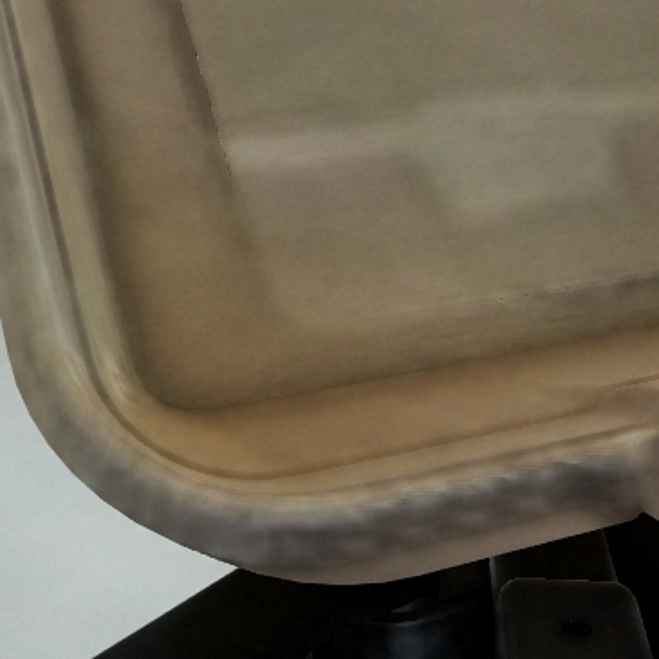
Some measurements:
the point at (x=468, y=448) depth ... 10.7 cm
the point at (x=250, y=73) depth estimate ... 15.5 cm
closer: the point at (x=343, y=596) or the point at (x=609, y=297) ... the point at (x=343, y=596)
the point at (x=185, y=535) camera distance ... 9.2 cm
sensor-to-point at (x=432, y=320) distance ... 14.5 cm
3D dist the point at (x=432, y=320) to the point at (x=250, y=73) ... 4.3 cm
